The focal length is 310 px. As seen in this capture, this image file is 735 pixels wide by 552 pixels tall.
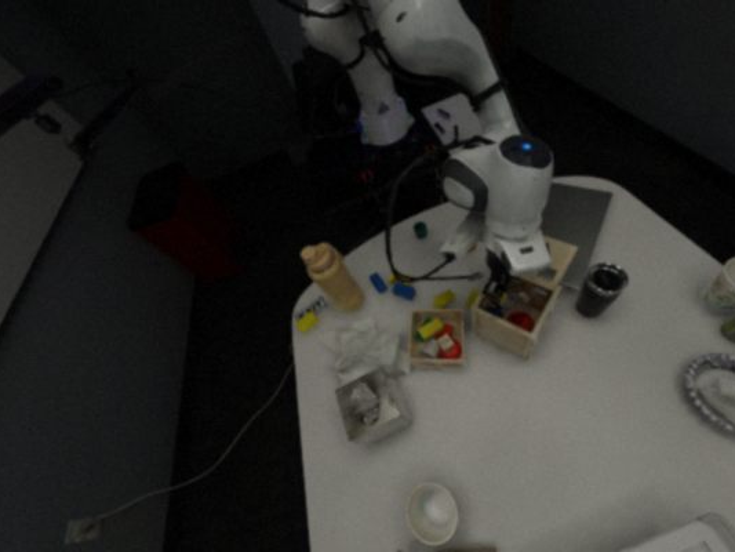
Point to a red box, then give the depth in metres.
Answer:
[170, 193], 1.819 metres

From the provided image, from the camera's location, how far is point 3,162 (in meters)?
1.315

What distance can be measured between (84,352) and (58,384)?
0.502 ft

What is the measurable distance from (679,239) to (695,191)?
1.224 metres

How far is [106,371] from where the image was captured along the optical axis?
140.7cm

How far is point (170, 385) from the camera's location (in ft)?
5.487

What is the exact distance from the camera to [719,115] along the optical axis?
1.317 m

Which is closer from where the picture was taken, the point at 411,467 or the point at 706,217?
the point at 411,467

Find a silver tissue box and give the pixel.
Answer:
(359, 403)

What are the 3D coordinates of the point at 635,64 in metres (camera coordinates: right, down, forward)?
(1.494, -1.175, 1.599)

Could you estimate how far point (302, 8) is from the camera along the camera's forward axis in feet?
1.936

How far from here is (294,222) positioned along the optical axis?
7.563ft

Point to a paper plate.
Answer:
(706, 374)

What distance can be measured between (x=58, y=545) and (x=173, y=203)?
1452mm

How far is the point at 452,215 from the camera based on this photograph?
993 mm

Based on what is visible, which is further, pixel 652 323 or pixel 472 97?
pixel 652 323

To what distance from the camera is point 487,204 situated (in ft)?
1.556

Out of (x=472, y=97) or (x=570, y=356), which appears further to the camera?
(x=570, y=356)

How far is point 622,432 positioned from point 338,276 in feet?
2.255

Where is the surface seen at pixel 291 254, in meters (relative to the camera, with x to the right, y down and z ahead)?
(-0.494, -0.145, 2.140)
